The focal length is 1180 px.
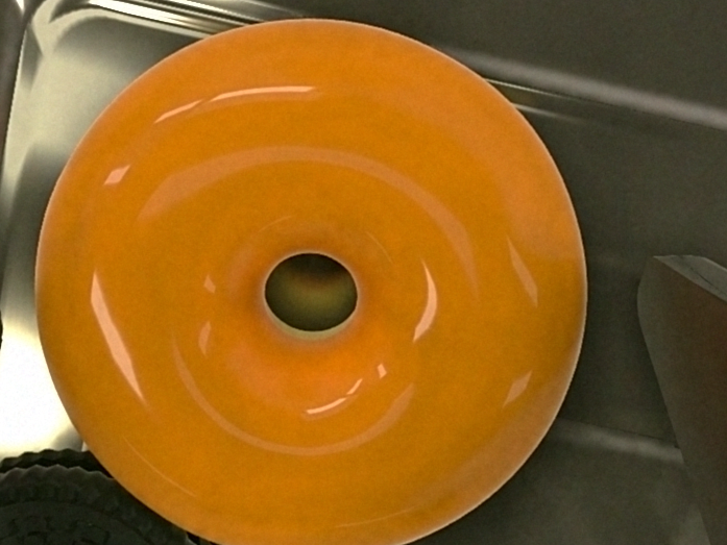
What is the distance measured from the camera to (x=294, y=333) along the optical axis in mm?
157

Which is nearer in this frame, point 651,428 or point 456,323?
point 456,323

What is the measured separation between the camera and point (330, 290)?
0.17 meters

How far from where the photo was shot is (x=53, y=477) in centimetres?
16.2

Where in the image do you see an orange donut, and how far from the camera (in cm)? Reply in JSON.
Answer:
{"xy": [347, 436], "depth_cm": 14.4}

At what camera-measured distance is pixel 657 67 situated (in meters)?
0.16

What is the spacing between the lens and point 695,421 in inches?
5.43

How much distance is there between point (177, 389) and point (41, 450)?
38 mm

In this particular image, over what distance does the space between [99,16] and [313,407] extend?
0.06 meters

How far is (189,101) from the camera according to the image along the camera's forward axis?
0.14 meters

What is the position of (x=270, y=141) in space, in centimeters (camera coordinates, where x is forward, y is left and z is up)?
(13.6, 1.1, 1.5)

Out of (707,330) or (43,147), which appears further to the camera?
(43,147)

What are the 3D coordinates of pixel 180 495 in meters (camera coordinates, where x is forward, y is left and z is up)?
(0.147, 0.023, -0.028)

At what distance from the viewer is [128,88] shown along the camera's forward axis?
14.2cm

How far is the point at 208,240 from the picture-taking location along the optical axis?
139 millimetres

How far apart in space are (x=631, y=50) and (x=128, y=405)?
8.3 centimetres

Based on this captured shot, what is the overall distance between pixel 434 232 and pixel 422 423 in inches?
0.93

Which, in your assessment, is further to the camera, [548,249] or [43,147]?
[43,147]
